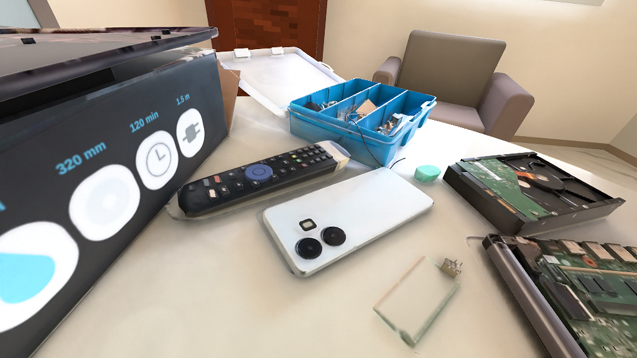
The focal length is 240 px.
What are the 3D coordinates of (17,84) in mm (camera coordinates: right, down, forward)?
(-92, -29, 73)

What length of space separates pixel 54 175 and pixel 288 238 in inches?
5.67

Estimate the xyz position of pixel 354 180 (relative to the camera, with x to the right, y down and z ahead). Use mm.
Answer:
(40, 2, 264)

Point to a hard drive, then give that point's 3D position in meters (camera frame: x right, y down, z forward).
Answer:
(540, 203), at (0.228, 0.025, 0.243)

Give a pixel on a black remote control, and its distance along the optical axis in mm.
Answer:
(213, 192), 212 mm

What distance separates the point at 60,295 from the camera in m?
0.140

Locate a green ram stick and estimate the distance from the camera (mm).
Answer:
(586, 279), 176 mm

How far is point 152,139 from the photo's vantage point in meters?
0.196

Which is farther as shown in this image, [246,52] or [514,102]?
[514,102]

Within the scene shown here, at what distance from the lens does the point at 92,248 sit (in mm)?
156

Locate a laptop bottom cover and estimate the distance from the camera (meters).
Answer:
[48, 58], 0.114 meters

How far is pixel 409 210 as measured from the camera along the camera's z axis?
0.233 metres

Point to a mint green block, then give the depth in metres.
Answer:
(428, 175), 0.279 metres

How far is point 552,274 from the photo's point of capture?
0.180m

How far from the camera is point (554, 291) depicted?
168mm

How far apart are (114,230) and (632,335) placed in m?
0.352

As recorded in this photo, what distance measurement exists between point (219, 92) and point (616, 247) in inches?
16.83

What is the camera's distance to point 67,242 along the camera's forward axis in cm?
14.0

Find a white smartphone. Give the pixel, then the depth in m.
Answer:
[350, 217], 0.219 m

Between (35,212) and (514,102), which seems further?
(514,102)

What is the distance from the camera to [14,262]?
4.58 inches

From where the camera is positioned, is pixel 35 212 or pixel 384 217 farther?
pixel 384 217
